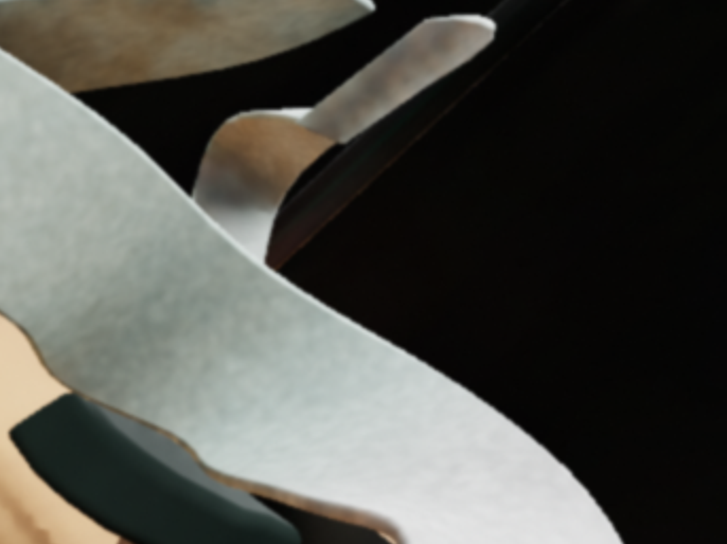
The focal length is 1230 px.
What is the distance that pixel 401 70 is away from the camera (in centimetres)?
20.8

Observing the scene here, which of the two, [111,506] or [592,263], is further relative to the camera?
[592,263]

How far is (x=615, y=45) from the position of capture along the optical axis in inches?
33.82

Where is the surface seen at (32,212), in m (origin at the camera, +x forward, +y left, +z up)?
(0.172, 0.047, 0.009)

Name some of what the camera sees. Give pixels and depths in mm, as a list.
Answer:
- white vr headset (208, 481): 295 mm

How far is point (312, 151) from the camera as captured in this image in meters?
0.32

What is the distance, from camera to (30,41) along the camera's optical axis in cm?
18.3

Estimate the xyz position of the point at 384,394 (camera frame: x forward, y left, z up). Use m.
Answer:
(0.197, -0.003, -0.020)

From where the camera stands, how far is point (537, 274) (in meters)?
0.88

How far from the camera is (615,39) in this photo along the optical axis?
0.86 m

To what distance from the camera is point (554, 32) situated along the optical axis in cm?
86.1

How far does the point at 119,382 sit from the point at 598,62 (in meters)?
0.71

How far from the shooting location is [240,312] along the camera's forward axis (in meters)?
0.20

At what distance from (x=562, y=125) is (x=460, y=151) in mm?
70

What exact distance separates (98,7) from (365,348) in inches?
2.72

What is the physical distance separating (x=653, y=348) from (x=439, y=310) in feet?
0.47
